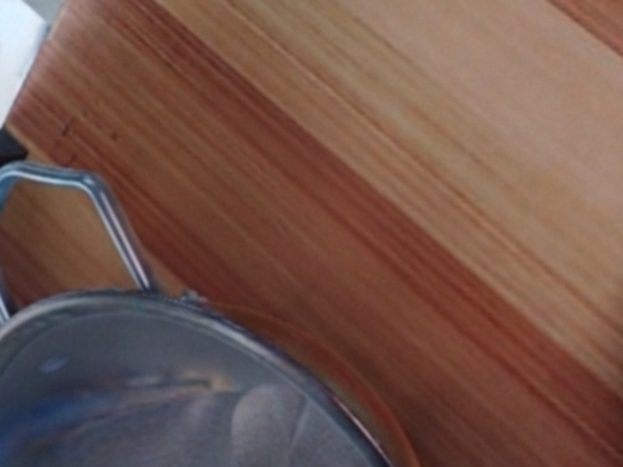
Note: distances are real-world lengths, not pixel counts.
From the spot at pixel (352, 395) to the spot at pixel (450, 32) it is 76 mm.
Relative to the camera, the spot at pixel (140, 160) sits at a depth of 156 mm.
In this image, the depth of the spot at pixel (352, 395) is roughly 81 mm.
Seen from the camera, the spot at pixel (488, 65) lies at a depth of 99 mm.
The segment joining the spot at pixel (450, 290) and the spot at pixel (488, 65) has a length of 54 mm.
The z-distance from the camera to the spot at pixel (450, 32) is 102 mm.
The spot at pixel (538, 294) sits 107 mm from the camera.
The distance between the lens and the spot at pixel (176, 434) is 136 mm.
